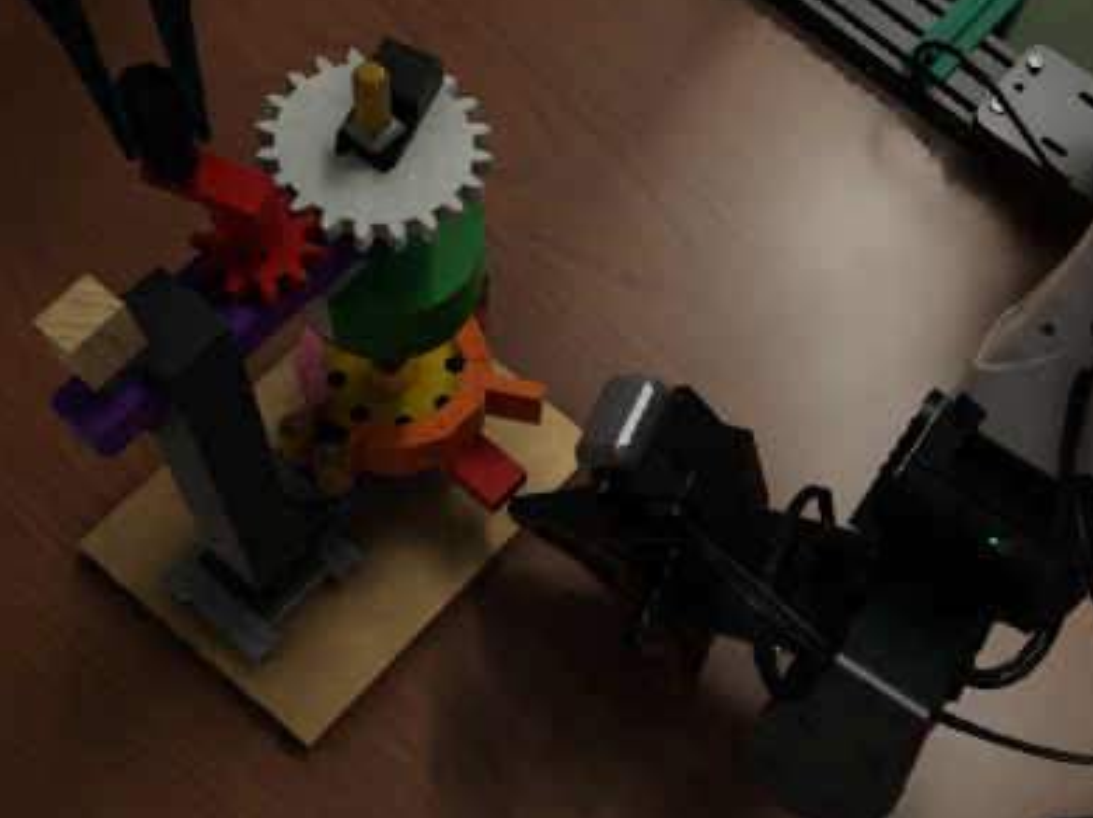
Q: How wide should I open the fingers to get around the wooden block peg at pixel (96, 357)?
A: Something like 22 millimeters.
Q: Need depth of the wooden block peg at pixel (96, 357) from the camera.
A: Approximately 361 millimeters.
